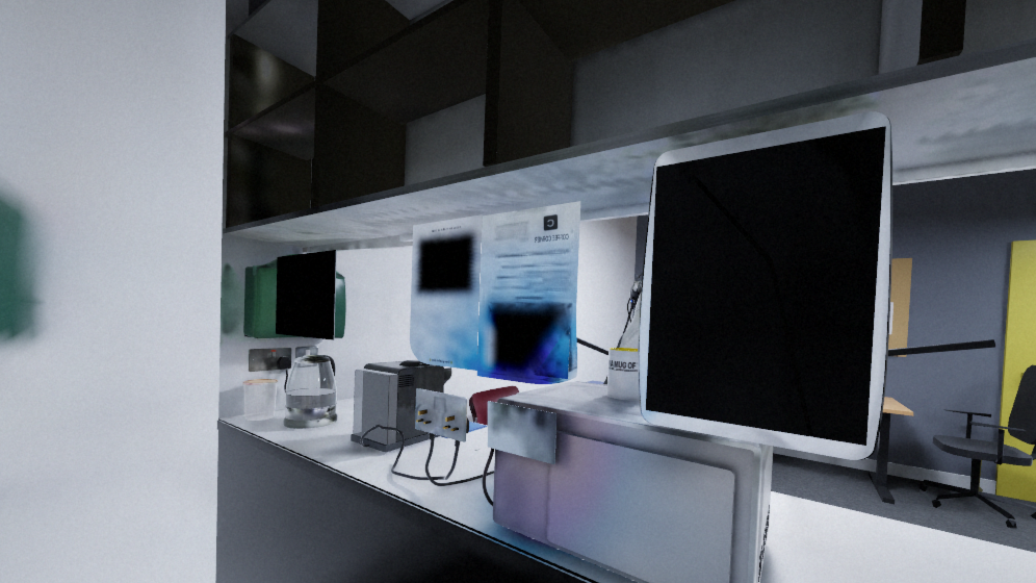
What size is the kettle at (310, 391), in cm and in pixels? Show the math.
True size ≈ 25.1 cm
Opposite edges: (310, 355), (310, 427)
Size in pixels = 427 − 355 = 72 px
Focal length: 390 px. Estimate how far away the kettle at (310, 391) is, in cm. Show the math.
Depth = focal length × true size ÷ size in pixels = 390 × 25.1 ÷ 72 = 136.0 cm
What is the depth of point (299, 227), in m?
1.217
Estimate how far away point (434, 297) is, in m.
0.789
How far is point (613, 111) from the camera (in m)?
0.866
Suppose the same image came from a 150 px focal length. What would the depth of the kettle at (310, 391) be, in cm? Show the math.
Depth = focal length × true size ÷ size in pixels = 150 × 25.1 ÷ 72 = 52.3 cm
